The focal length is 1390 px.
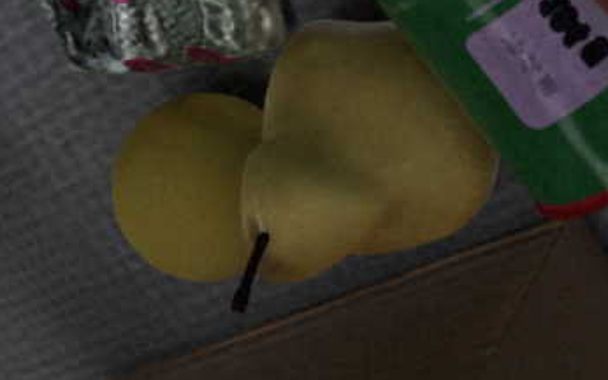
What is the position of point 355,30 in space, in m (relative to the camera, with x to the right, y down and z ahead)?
(0.015, -0.047, 0.409)

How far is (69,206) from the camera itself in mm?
585

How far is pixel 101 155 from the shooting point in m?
0.56

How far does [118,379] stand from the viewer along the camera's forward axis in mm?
639

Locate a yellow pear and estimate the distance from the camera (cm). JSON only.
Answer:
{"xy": [345, 90], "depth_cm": 39.5}

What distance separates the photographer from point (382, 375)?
44.2 centimetres

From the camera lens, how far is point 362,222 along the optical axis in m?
0.39

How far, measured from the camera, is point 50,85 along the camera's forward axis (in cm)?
54.3

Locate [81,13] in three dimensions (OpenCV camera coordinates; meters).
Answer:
(-0.076, -0.061, 0.477)

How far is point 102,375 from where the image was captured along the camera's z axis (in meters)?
0.65

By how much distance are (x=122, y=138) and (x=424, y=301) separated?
0.14 m

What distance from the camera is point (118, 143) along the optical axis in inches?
21.46
